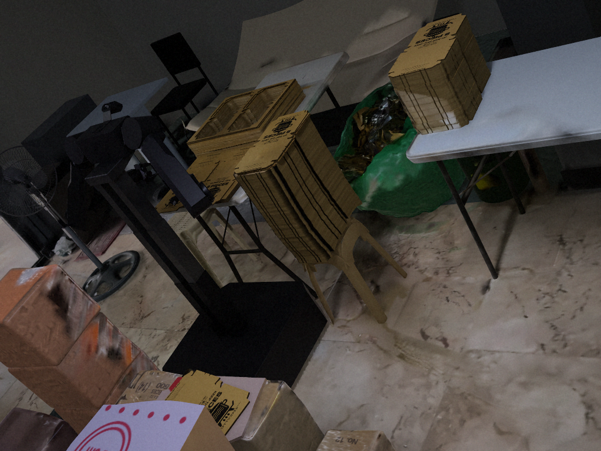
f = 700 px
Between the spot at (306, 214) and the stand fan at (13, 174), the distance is 2.36 m.
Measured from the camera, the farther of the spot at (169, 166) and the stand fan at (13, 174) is the stand fan at (13, 174).
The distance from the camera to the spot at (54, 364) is 2.57 m.
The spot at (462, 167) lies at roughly 3.30 m from the camera.
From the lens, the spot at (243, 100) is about 3.76 m away.
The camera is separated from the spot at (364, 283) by 3.04 m.
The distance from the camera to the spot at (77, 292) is 2.67 m.
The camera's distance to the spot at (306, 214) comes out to 2.82 m.
